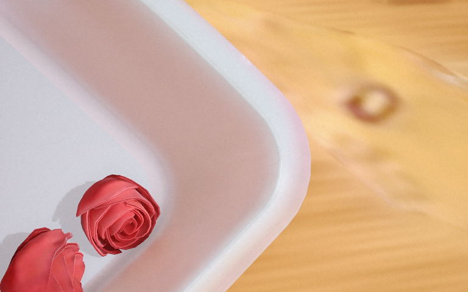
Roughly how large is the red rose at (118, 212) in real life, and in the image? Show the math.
Actual size ~ 2.9 cm
Opposite edges: (86, 235), (148, 191)
Apparent size = sqrt((148 - 86)**2 + (235 - 191)**2) = 76 px
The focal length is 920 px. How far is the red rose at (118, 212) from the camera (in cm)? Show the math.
Distance = focal length * actual size / apparent size = 920 * 2.9 / 76 = 35.1 cm
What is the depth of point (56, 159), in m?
0.379
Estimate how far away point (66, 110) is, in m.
0.390
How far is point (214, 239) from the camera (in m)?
0.317
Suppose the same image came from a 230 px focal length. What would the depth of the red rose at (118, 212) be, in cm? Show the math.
Distance = focal length * actual size / apparent size = 230 * 2.9 / 76 = 8.8 cm
